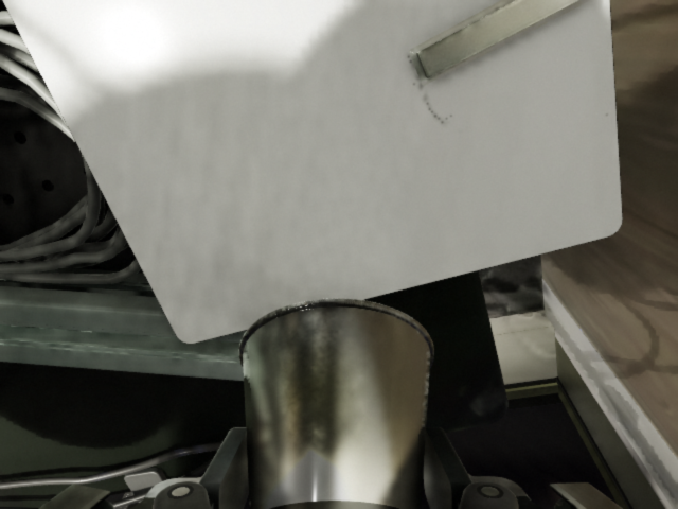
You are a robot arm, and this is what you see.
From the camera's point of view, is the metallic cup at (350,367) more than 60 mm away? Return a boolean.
true
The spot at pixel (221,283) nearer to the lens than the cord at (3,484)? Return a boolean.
true
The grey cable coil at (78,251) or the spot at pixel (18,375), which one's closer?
grey cable coil at (78,251)
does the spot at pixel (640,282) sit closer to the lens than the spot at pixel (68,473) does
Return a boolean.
false
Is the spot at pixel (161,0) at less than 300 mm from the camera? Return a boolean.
true
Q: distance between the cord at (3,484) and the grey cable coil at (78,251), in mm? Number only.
228
